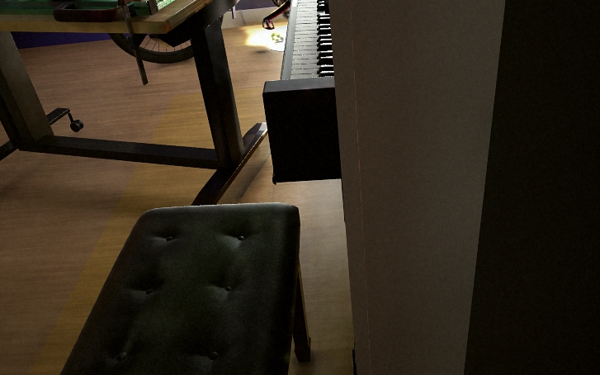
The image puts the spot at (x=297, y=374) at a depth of 1.30 meters.
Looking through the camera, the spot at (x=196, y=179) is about 2.09 meters away.
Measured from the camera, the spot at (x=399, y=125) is 0.46 meters away.
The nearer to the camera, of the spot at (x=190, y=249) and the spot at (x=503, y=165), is the spot at (x=503, y=165).
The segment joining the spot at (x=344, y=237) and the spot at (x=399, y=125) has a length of 1.26 meters.
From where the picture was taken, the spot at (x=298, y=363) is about 1.33 meters away.
